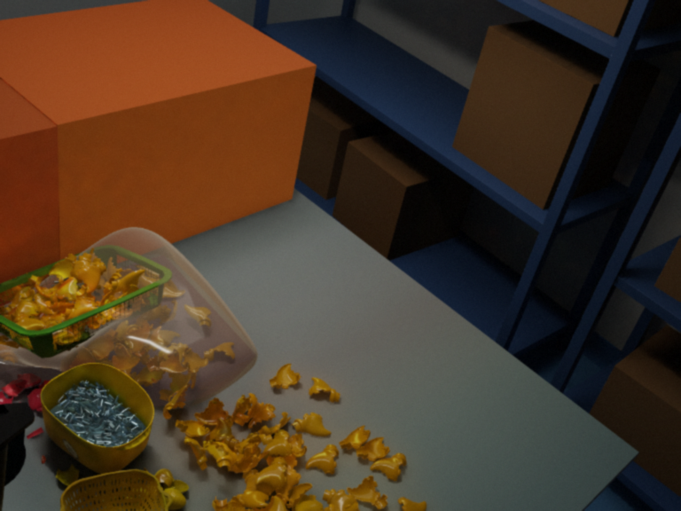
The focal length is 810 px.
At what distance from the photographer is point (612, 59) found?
2.160 metres

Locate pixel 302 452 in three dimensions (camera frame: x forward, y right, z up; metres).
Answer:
(1.580, -0.074, -0.386)

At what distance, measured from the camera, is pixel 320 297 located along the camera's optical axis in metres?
2.012

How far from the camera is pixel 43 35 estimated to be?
76.23 inches

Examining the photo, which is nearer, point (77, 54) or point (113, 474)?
point (113, 474)

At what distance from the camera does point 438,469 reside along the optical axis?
1644mm

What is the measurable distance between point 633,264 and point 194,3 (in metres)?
1.487

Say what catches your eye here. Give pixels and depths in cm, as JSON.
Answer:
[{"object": "yellow shell fragments", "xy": [70, 273], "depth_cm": 174.6}, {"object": "yellow mesh basket", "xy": [164, 507], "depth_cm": 136.6}, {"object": "green basket", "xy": [39, 345], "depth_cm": 156.6}]

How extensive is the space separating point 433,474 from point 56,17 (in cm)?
143.5

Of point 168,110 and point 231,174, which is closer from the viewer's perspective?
point 168,110

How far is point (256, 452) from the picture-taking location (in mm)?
1563

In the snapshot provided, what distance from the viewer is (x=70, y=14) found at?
2064 mm

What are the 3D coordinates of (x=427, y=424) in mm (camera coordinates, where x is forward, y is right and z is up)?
(1738, 188, -363)

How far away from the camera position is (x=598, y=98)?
2.221 meters

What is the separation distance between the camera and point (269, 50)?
211.8 cm

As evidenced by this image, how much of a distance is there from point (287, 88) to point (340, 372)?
74.5cm

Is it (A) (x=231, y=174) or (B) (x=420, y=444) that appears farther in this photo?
(A) (x=231, y=174)

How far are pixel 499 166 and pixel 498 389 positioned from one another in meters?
1.000
